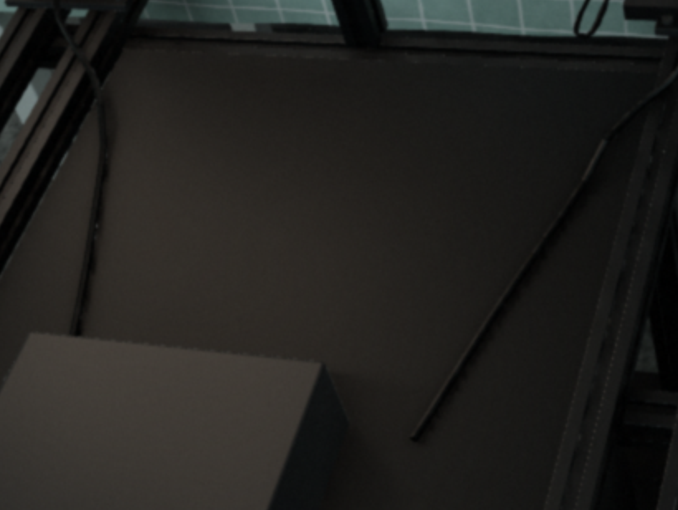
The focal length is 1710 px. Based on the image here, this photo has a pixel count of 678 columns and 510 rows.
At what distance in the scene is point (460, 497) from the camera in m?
1.14

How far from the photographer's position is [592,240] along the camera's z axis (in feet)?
4.13

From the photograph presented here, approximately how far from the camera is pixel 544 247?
1.26 meters

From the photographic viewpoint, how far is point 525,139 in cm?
134.6

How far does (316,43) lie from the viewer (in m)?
1.49

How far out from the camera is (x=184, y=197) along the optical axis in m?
1.40

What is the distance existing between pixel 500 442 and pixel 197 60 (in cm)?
50.9

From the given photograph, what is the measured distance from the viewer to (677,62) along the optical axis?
4.377ft

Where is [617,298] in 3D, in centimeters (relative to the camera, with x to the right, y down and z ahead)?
(19.7, 3.1, 119.5)

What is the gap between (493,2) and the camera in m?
1.54

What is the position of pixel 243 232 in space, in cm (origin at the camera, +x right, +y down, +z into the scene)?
(-7.4, -1.8, 135.4)

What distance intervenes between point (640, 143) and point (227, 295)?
0.34m

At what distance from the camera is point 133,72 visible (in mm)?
1515

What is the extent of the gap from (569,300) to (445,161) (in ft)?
0.60

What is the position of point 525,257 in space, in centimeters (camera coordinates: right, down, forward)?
(13.8, 0.2, 126.6)
